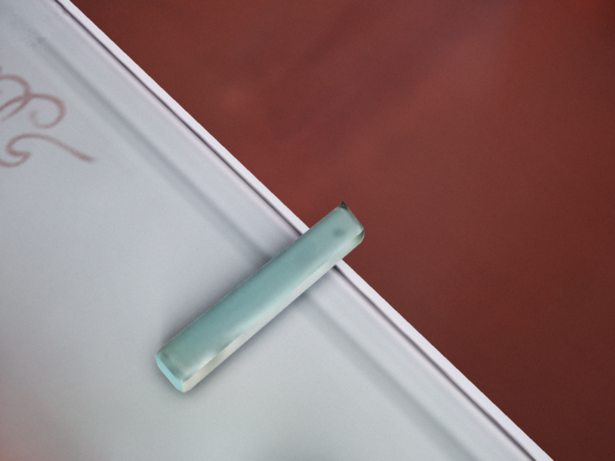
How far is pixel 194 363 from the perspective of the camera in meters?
0.529

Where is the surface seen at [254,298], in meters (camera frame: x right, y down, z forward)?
(-0.024, 0.031, 0.545)

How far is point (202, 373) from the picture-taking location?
0.532m

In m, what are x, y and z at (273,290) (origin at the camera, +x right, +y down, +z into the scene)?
(-0.015, 0.027, 0.547)

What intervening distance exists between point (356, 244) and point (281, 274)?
0.041 m

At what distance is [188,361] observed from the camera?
53.0 cm

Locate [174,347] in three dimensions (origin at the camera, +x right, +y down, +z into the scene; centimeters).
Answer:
(-5.9, 5.2, 53.3)

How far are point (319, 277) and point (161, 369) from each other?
0.085 m

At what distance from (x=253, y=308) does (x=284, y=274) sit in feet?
0.074

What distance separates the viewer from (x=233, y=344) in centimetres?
53.7

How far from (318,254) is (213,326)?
60mm

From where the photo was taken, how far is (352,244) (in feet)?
1.845

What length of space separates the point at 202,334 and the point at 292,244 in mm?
61

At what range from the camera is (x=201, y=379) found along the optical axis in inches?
21.10

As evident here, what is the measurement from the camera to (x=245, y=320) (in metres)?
0.539

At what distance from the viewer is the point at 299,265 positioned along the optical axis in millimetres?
553

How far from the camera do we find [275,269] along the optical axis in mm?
552
